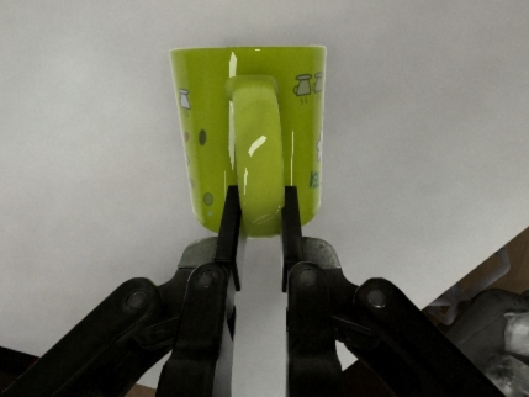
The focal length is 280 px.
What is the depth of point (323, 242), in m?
0.098
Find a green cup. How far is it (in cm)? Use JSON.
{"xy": [231, 116], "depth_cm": 12.7}
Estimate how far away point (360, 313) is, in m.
0.075
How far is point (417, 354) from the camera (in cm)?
6.7
